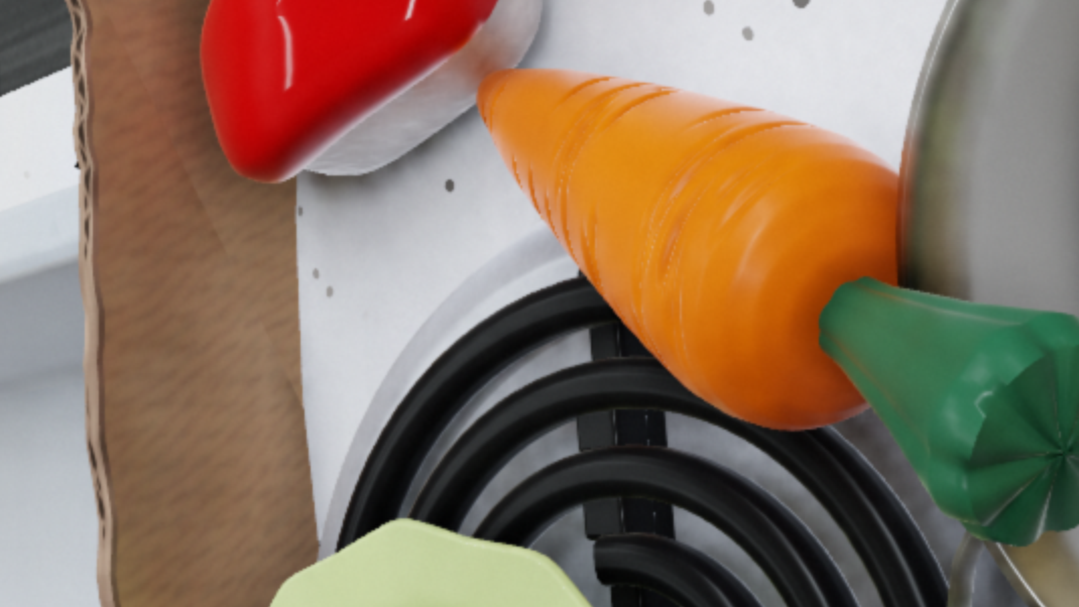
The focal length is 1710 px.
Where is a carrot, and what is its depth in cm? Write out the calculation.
Pixel: (708, 216)
Edges: (715, 407), (881, 157)
Size in the image = sqrt((881 - 715)^2 + (407 - 157)^2) = 300 px
Actual size ≈ 2.8 cm
Depth = focal length * actual size / size in the image = 1710 * 2.8 / 300 = 16.0 cm
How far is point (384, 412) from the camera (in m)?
0.246
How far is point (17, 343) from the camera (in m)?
0.387
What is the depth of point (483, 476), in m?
0.225
